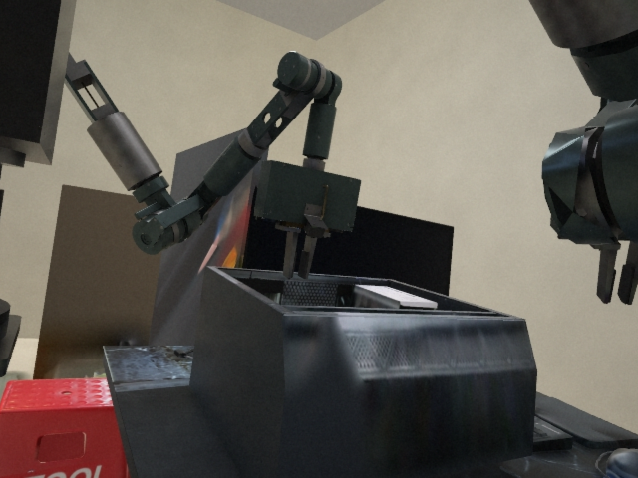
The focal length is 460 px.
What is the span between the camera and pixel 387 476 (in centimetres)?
47.7

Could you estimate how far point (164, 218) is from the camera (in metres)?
0.724

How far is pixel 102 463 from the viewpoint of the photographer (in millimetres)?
1461

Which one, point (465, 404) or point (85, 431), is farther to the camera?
point (85, 431)

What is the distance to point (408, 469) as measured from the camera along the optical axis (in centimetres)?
49.0

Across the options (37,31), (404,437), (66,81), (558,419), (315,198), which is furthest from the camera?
(558,419)

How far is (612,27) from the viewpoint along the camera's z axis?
13.7 centimetres

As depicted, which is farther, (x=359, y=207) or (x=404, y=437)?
(x=359, y=207)

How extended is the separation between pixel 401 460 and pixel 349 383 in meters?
0.113

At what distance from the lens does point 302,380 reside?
432mm

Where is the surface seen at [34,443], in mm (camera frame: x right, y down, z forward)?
(-843, 607, 1378)

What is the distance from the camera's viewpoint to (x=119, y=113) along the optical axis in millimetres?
749

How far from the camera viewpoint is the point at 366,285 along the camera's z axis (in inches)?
33.44

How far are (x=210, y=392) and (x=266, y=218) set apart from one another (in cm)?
25.5

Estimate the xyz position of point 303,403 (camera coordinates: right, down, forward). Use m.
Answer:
(-0.014, 0.155, 0.430)

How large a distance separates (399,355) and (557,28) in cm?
39.6

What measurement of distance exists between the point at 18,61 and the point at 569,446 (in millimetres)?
822
